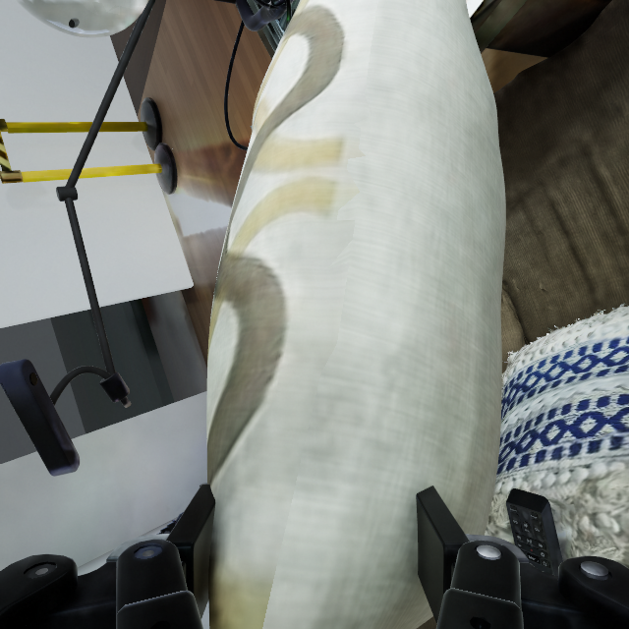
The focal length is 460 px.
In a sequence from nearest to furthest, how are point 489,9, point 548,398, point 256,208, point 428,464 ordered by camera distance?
point 428,464 → point 256,208 → point 489,9 → point 548,398

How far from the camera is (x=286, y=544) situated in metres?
0.107

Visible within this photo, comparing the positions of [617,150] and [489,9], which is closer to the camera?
[489,9]

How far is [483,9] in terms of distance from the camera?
51.6 centimetres

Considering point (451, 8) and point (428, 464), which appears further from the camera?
point (451, 8)

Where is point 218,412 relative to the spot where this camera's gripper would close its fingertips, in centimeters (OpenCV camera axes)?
(-3.2, -2.9, 0.7)

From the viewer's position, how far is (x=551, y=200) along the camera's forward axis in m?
0.728

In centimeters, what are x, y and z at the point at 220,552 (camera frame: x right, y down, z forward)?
(-2.3, 5.8, 11.1)

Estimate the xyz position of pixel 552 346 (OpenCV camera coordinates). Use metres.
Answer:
(0.369, 0.049, 0.713)

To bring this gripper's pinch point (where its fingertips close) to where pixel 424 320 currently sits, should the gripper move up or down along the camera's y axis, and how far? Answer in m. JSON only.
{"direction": "up", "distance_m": 0.059}

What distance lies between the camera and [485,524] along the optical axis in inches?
6.71

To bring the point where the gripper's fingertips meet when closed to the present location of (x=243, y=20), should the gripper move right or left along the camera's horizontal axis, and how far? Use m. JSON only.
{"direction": "left", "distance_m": 0.121}

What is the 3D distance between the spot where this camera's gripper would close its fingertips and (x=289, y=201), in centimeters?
12.2

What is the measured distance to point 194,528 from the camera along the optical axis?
11.0cm

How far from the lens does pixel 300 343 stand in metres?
0.145

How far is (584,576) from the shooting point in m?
0.086

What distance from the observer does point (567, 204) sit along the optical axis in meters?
0.712

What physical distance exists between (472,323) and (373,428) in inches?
3.14

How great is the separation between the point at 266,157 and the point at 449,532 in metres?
0.186

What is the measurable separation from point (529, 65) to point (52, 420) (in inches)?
51.26

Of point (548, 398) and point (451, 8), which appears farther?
point (548, 398)

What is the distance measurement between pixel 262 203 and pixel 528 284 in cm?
72.8

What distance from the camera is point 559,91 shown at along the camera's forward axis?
26.73 inches

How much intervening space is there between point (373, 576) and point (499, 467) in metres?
0.529

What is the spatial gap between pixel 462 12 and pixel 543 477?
44.9 cm

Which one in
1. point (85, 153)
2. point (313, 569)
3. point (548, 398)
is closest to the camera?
point (313, 569)

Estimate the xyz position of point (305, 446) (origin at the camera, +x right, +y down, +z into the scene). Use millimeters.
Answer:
(-2, 35, 122)
